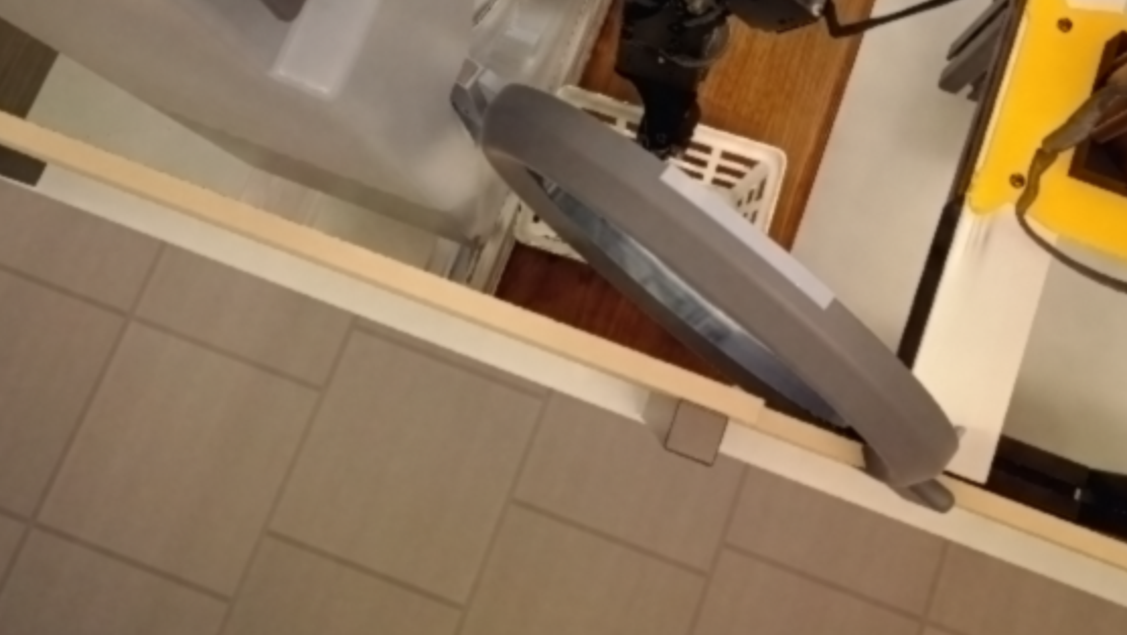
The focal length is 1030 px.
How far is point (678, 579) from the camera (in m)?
1.455
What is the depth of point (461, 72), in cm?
43.2
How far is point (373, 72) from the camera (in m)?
0.320
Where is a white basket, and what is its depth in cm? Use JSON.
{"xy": [775, 165], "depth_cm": 63.2}
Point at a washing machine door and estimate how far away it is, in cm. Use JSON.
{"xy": [775, 345], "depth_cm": 33.9}
